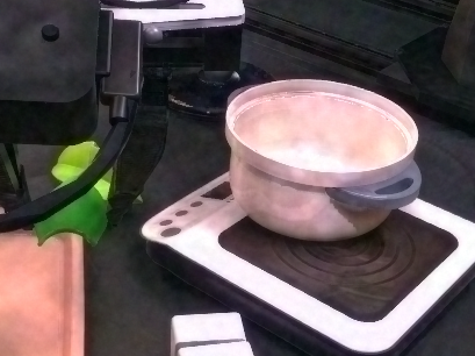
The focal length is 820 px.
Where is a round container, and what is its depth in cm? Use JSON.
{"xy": [302, 156], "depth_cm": 56.5}
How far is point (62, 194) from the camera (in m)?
0.22
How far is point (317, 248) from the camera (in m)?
0.49
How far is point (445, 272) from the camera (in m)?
0.48
